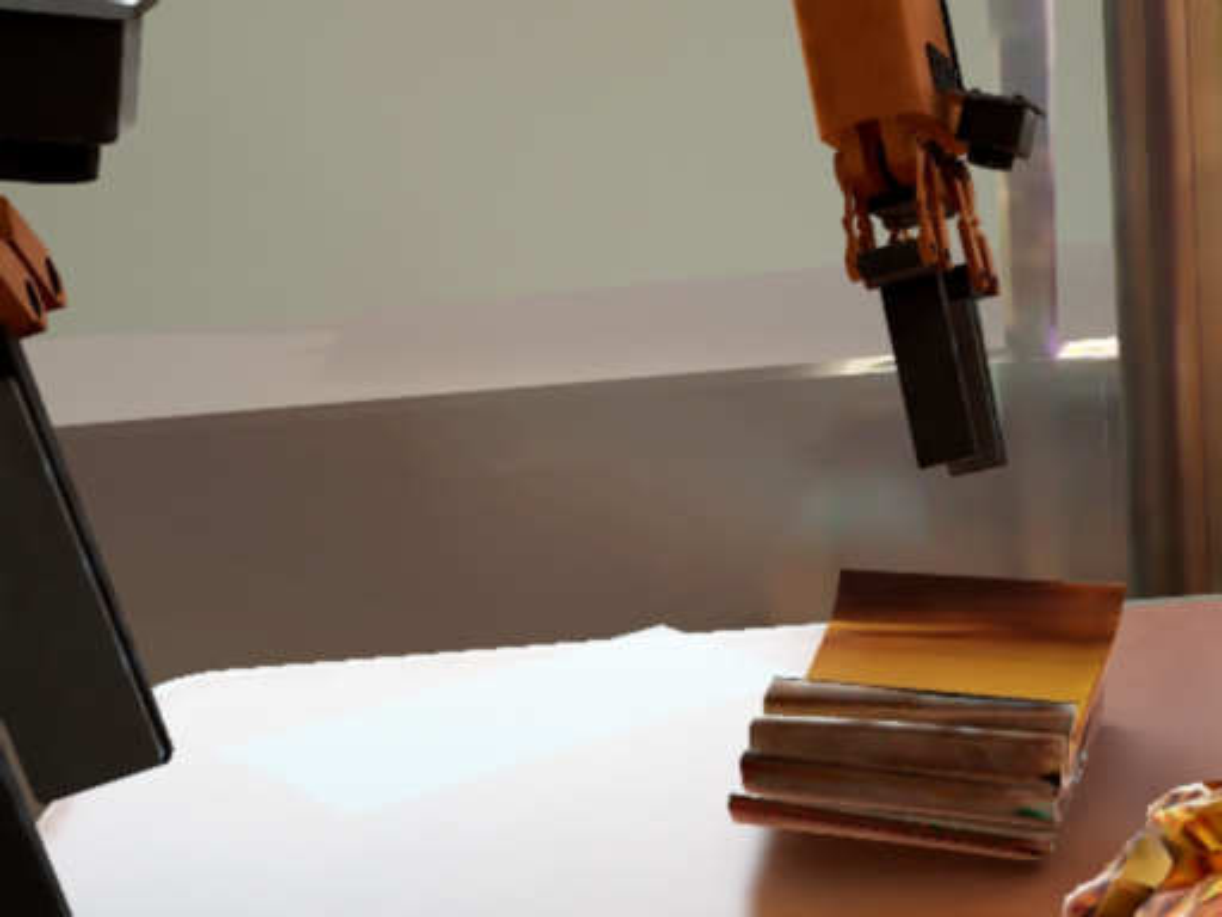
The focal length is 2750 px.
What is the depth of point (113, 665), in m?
0.410
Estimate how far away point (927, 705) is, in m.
0.909
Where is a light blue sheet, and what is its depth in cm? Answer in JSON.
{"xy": [476, 724], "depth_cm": 108.2}
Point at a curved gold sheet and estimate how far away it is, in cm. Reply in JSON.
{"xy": [1058, 655], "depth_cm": 97.9}
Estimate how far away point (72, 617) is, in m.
0.408
